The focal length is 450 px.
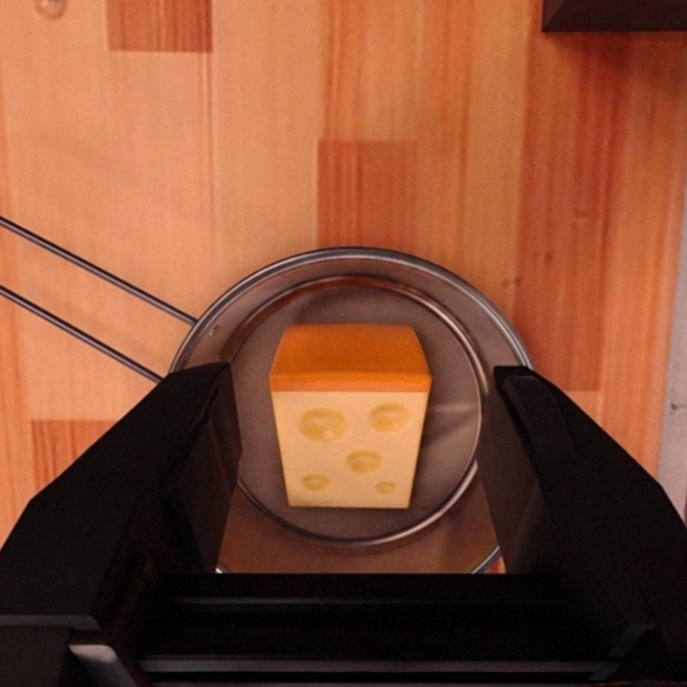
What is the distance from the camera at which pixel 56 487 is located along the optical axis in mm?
57

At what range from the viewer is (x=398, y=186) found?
0.135m

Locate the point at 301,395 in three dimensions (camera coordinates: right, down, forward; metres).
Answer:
(-0.010, 0.013, 0.107)

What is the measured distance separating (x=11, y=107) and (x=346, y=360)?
12.5 centimetres

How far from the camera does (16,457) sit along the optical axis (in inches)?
5.66

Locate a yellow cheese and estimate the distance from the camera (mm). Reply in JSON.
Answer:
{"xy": [347, 416], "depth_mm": 111}

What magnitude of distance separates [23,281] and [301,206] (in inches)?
3.48

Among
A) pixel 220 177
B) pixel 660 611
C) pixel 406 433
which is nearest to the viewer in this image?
pixel 660 611

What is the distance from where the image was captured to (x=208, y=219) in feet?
0.448

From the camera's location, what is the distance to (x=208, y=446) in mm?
74

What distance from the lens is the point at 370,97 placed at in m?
0.133

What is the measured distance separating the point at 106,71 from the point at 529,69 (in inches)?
4.86

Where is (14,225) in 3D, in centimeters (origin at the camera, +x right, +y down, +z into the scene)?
(-8.0, -2.9, 11.0)

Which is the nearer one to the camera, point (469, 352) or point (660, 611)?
point (660, 611)

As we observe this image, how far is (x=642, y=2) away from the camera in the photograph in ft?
0.385

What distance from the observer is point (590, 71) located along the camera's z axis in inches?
5.19

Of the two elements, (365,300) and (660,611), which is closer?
(660,611)

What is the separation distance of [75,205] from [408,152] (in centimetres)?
10.1
